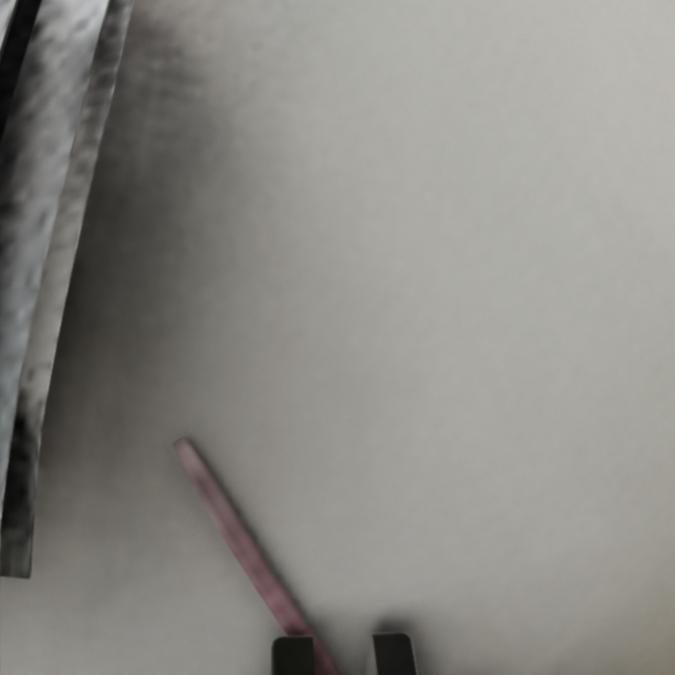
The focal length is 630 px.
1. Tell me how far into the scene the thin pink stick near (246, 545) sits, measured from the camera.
around 10.9 centimetres
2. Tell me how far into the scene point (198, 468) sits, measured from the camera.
around 10.9 centimetres
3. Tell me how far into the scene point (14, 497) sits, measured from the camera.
around 7.9 centimetres
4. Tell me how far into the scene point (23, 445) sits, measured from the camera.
around 7.9 centimetres
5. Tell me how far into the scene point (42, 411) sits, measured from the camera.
around 7.9 centimetres
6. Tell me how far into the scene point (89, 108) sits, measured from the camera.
around 8.1 centimetres
